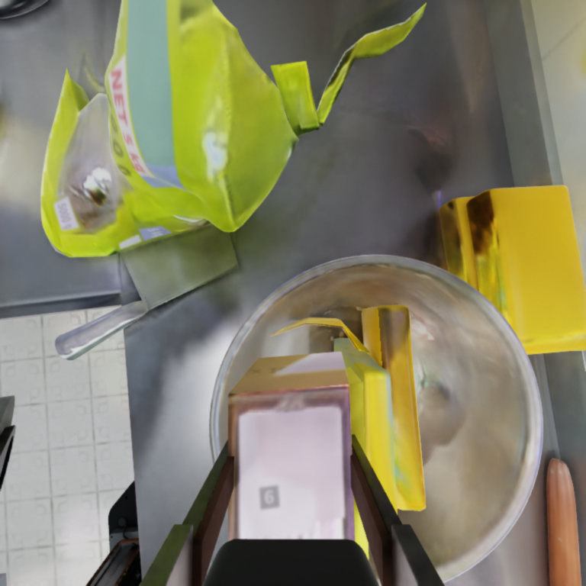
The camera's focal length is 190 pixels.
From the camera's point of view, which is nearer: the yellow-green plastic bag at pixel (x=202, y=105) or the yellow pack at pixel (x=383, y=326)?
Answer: yellow-green plastic bag
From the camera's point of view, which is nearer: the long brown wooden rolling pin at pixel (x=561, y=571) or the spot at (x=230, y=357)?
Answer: spot at (x=230, y=357)
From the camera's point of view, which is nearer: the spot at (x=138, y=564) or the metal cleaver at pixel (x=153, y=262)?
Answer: metal cleaver at pixel (x=153, y=262)
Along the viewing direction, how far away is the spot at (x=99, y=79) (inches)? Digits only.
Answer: 11
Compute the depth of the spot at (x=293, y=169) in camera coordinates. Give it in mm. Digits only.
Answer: 280
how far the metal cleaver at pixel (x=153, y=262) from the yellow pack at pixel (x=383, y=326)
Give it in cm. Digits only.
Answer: 31
